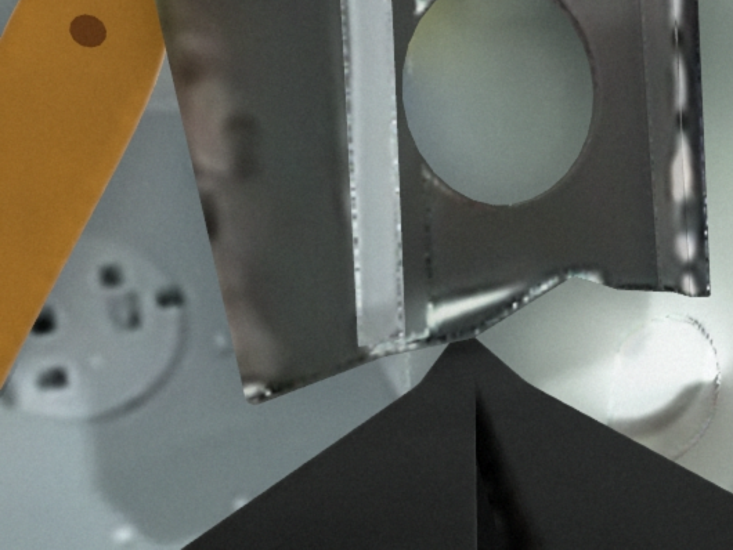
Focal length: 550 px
1. Would you need to slide right to line up with the point at (563, 335)? True or false?
true
2. Report the distance the point at (563, 335) lies ahead of the fingertips along the gripper's heading. Give it in mm.
9
3. Which way should I jog the tool to line it up with the point at (577, 15), left or right?
right
4. image from the wrist: is it up or down to get on the point at (412, 42)
up
5. Using the camera on my hand, how far up or down is the point at (577, 15) from where I point? Give it in mm.
up: 64
6. How deep is the point at (412, 42) relative to the fingertips, in the gripper's pointing direction? Give it in mm.
13
7. teleop check: sideways distance from claw to the point at (412, 42)? Give it in mm.
left: 10
